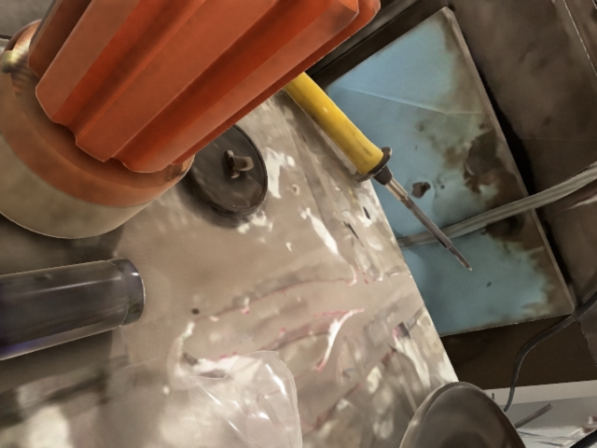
1. depth from camera for the clear plastic wrapper at (255, 422)
Give it in inches.
~6.3 in
2. Am I right that the dark grey cylinder at (62, 317) is closer to the camera than the spot at (90, 370), or not?
yep
3. How far away does the yellow soldering iron at (371, 167) sit from the point where this was shot in inches?
~11.8 in
4. Give me the range from the camera to the spot at (385, 344). Give it in inches.
~10.7 in
5. Compare the depth of the spot at (90, 441) and the spot at (381, 318); which is closer to the camera?
the spot at (90, 441)
6. In three-dimensional space, how far apart are the clear plastic wrapper at (255, 422) and the spot at (77, 95) in inches?
~4.8 in
7. Tell me which of the spot at (199, 38) and the spot at (382, 410) sits nearer to the lens.
the spot at (199, 38)
8. How far from the spot at (90, 370) is the spot at (199, 38) in inches?
~4.5 in
